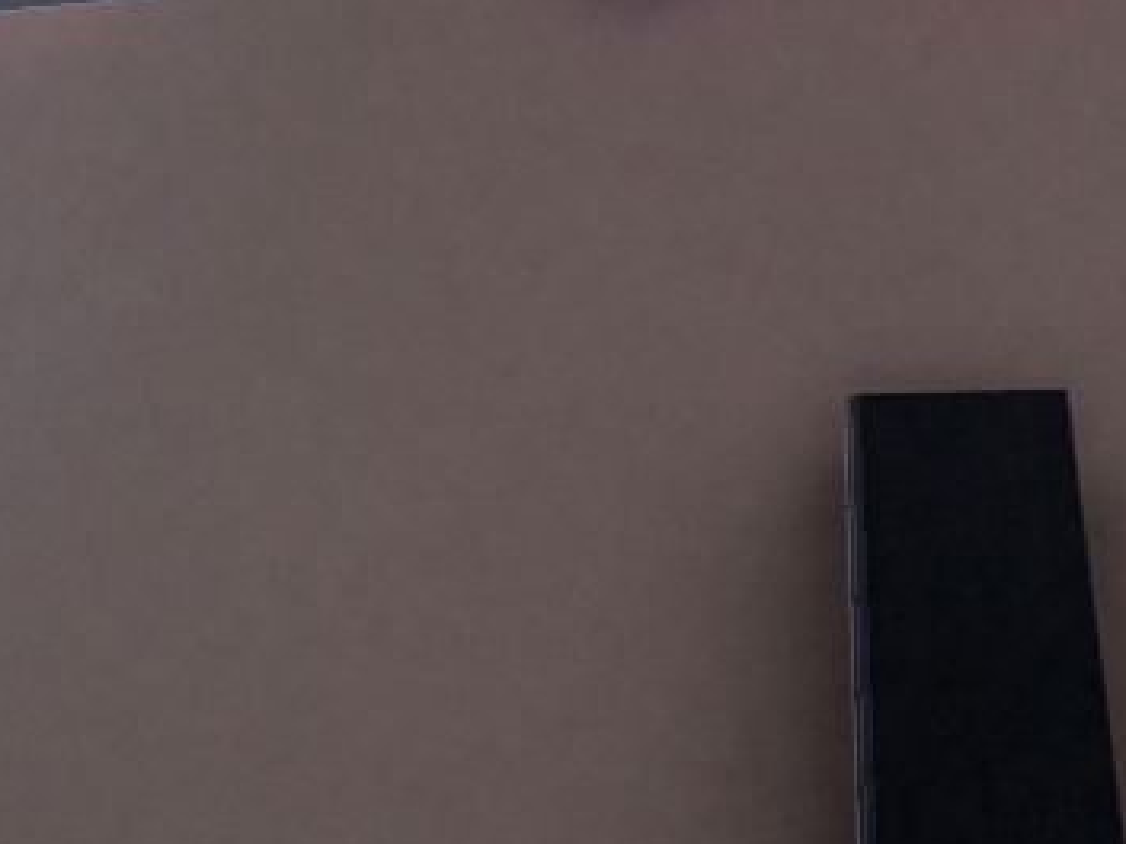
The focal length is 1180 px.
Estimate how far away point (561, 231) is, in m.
0.261
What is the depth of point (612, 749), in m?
0.210
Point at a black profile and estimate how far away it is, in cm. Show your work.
Location: (974, 711)
Edge pixels: (857, 837), (1122, 829)
Size in pixels = sqrt((1122 - 857)^2 + (837 - 829)^2) = 265 px
Actual size: about 3.9 cm
Depth = focal length * actual size / size in pixels = 1180 * 3.9 / 265 = 17.4 cm
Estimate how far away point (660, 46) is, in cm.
28.1
